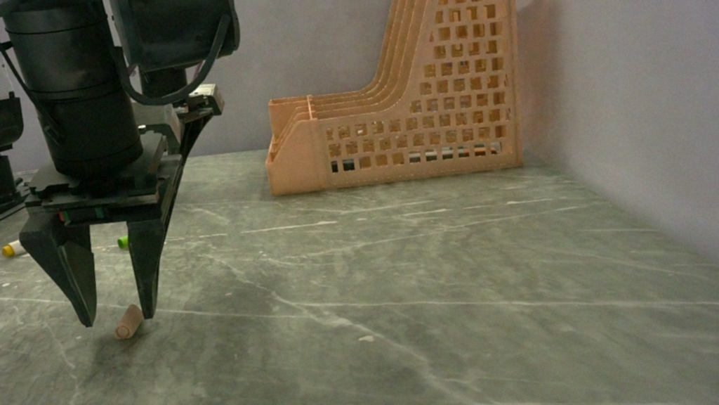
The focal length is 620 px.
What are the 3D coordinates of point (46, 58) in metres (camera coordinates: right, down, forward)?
(-0.180, -0.083, 0.358)

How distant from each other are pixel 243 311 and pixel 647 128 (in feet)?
1.184

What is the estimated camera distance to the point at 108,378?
374 mm

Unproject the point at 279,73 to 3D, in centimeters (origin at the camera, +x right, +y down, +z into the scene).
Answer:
(-14.4, -23.3, 112.8)

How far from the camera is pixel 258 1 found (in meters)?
1.099

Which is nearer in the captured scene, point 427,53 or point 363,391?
point 363,391

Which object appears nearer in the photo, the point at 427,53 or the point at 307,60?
the point at 427,53

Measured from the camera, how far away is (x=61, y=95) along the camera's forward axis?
36.9 cm

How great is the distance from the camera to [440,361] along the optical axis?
0.354 metres

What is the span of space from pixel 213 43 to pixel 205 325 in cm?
19.0

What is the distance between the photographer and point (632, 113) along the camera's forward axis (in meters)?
0.546

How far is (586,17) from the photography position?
0.629m

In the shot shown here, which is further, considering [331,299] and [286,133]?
[286,133]

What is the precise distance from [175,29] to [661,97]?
37.1 centimetres

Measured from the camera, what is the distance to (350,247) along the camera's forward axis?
56.1 centimetres

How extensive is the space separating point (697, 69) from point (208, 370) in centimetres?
39.0

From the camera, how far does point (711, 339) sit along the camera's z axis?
0.348 metres

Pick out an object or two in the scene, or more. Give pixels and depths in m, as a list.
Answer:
- brown pen cap (121, 328): 0.422 m
- orange divided rack (488, 76): 0.890 m
